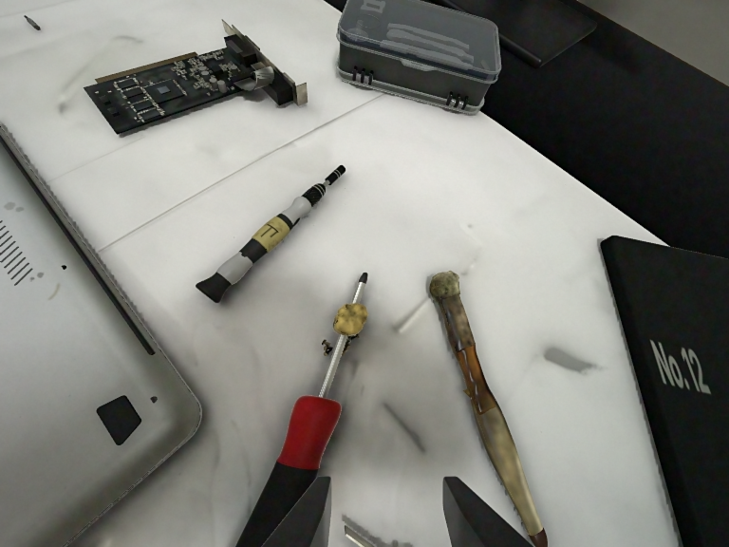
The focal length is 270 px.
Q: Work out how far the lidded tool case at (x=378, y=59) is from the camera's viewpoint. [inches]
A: 10 inches
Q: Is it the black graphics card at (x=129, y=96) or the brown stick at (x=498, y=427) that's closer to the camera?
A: the brown stick
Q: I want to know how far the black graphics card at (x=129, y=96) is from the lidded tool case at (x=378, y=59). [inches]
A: 9 inches
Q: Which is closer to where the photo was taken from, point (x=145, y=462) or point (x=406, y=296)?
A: point (x=145, y=462)
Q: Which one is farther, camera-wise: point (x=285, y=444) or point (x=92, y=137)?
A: point (x=92, y=137)
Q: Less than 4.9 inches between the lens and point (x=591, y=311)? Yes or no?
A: no
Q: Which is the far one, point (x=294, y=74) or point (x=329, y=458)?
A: point (x=294, y=74)
